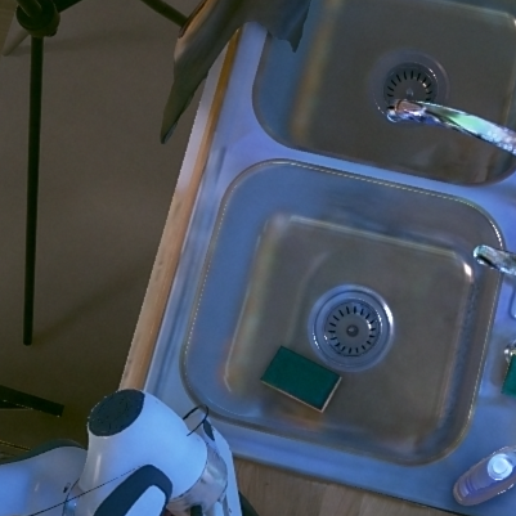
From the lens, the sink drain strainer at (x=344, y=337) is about 200 cm away.
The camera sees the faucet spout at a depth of 155 cm.
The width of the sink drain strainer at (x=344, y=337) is 8 cm.
